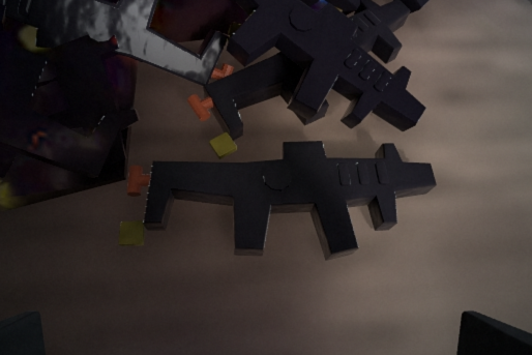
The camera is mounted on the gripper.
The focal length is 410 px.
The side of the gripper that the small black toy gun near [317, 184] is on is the right.
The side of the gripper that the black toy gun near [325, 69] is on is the right.
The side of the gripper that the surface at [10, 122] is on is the left.
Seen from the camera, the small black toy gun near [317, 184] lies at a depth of fourteen centimetres.
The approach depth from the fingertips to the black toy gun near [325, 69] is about seven centimetres.
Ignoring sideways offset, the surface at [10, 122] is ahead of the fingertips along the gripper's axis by four centimetres.
